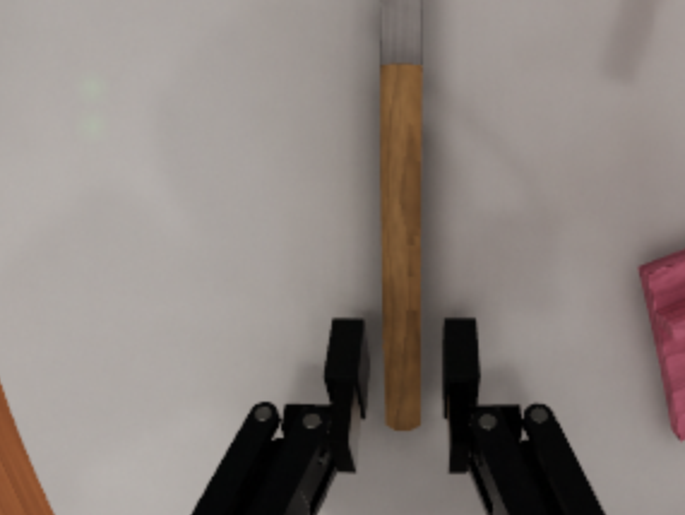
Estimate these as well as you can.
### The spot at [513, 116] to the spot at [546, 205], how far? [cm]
Around 2.5 cm.

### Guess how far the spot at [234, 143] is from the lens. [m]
About 0.147 m.

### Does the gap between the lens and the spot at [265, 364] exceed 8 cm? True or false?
True.

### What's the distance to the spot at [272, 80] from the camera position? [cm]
14.1 cm from the camera.

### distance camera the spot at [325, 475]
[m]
It's 0.114 m away.

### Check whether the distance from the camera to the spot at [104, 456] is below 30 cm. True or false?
True.

